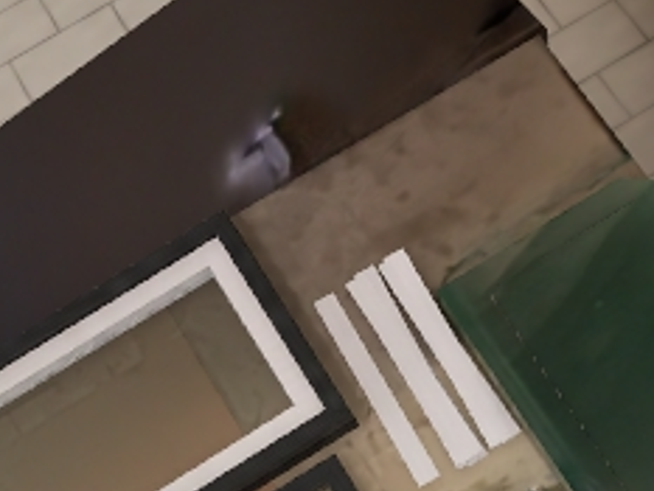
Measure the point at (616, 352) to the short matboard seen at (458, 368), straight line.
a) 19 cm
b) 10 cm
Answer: a
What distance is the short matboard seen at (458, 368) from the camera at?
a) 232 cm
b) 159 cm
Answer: b
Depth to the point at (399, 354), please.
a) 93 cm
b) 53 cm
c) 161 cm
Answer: c
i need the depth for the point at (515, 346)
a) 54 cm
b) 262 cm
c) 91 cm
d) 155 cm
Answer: d
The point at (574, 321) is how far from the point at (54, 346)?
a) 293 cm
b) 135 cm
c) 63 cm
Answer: c
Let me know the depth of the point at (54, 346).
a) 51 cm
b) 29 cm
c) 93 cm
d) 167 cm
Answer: d
